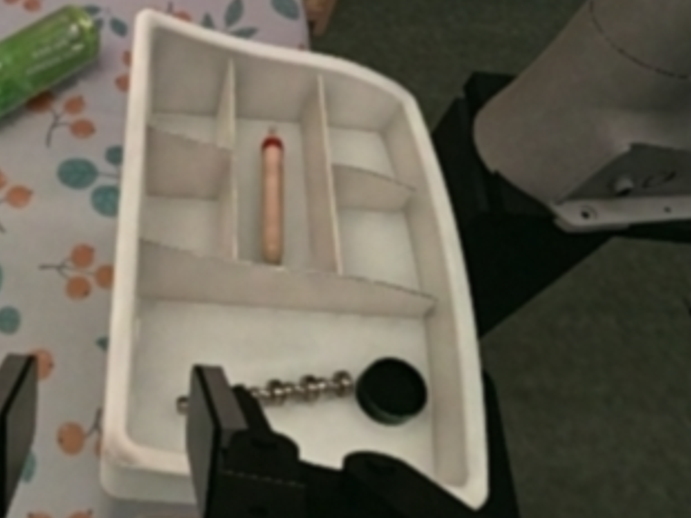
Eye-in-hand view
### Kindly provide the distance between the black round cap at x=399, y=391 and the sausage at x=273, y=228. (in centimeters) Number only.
9.4

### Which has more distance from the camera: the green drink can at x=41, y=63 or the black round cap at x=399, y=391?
green drink can

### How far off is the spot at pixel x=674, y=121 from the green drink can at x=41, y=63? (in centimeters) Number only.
51.1

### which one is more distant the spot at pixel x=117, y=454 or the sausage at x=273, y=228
sausage at x=273, y=228

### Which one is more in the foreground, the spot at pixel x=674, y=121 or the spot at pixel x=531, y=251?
spot at pixel x=674, y=121

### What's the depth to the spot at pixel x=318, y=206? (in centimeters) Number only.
32.8

